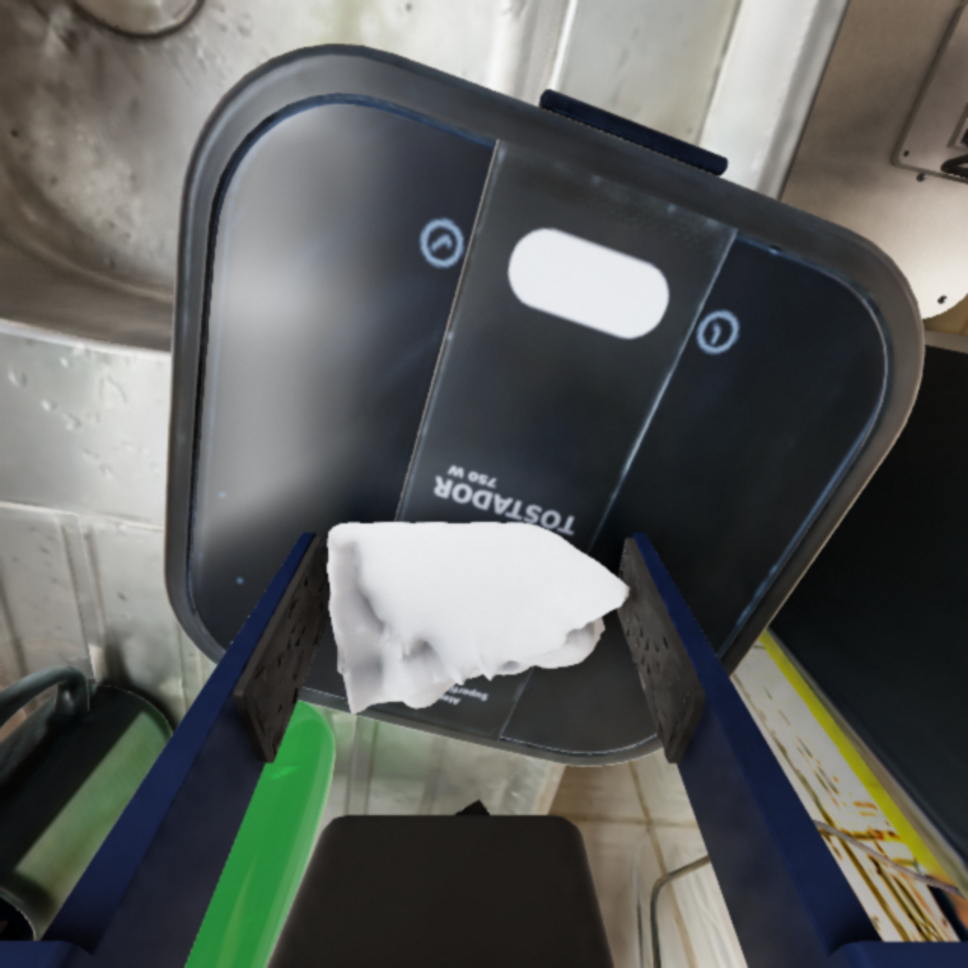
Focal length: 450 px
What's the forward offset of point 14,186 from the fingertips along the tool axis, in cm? 20.3 centimetres
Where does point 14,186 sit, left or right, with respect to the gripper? left
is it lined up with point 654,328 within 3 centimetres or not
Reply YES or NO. NO
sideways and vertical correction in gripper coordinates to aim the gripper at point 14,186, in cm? left 26.4 centimetres and up 10.6 centimetres
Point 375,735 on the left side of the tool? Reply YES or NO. YES
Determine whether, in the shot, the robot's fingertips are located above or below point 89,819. above
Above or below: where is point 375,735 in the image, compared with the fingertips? below
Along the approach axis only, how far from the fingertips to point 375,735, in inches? 2.4 inches
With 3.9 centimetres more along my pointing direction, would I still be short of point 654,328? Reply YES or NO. NO
